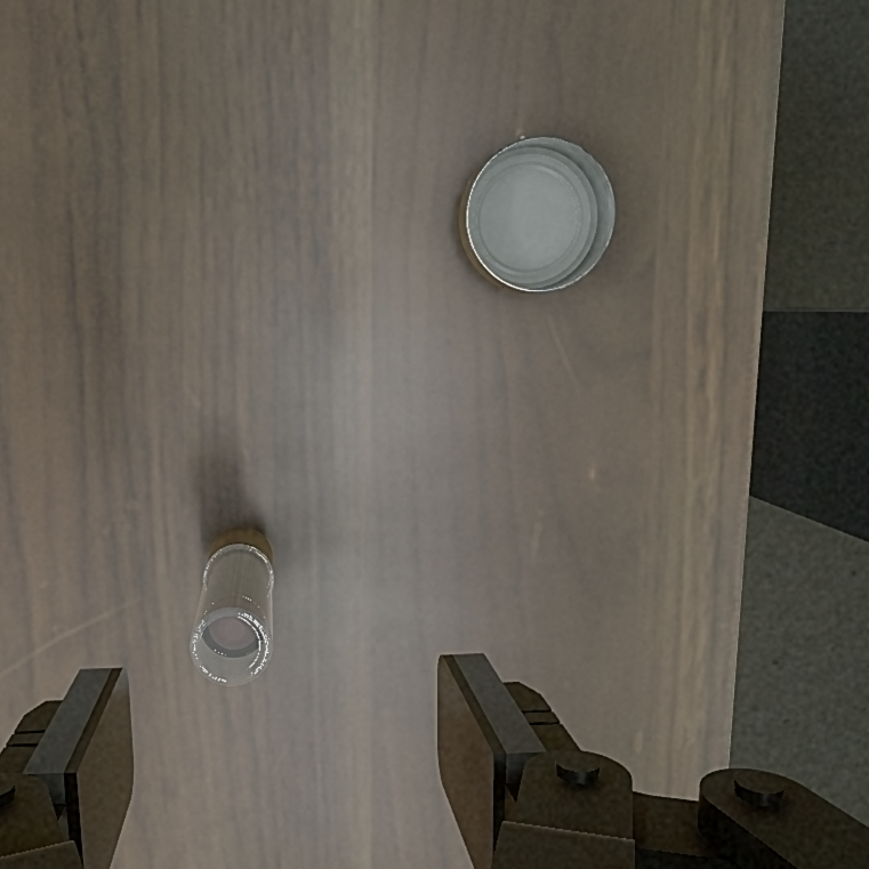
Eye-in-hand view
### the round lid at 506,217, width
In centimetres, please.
4.1 centimetres

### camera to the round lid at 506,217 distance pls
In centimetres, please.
25.4 centimetres

